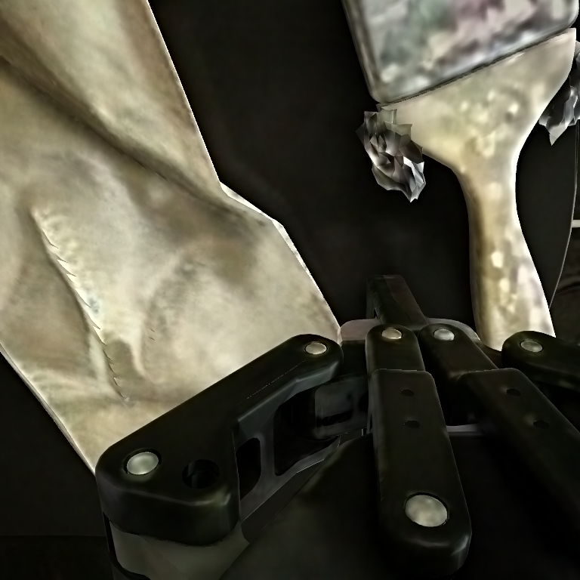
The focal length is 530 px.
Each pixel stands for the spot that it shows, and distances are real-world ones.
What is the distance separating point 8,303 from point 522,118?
15.9 centimetres

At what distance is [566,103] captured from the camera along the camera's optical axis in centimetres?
13.8

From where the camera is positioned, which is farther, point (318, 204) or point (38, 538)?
point (38, 538)

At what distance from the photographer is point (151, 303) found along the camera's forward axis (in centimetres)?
16.6

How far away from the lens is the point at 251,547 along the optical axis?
0.074m

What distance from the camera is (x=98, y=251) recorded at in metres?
0.160

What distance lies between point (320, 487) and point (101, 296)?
10.9cm

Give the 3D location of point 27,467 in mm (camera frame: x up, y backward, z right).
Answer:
(-69, -205, -102)

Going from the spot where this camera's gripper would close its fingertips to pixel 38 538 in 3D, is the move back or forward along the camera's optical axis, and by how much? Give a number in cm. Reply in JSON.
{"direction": "forward", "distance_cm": 101.8}

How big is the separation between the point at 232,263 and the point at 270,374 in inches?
2.45

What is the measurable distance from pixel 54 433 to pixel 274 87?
148mm

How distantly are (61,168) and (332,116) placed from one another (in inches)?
3.11

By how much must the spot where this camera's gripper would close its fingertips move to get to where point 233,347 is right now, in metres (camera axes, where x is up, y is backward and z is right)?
(-0.016, -0.006, -0.048)

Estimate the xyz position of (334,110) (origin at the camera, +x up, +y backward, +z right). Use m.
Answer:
(0.051, -0.150, 0.013)

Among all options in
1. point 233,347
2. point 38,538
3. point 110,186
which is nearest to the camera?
point 110,186

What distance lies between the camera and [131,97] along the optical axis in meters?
0.137

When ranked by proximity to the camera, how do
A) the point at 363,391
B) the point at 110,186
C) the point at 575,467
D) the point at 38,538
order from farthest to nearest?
the point at 38,538, the point at 110,186, the point at 363,391, the point at 575,467

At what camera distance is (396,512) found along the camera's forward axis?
70mm

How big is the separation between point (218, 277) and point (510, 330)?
0.301 ft

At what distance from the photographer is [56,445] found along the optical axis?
201 millimetres

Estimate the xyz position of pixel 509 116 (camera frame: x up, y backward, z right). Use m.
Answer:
(0.045, -0.137, 0.057)

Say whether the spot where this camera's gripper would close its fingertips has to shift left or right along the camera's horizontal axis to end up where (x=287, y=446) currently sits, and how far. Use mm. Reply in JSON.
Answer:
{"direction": "left", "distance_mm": 30}

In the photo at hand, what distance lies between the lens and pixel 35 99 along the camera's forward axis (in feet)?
0.481

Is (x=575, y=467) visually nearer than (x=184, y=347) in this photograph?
Yes

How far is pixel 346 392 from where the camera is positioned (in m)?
0.118

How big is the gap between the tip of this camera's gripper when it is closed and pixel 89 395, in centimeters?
10.4
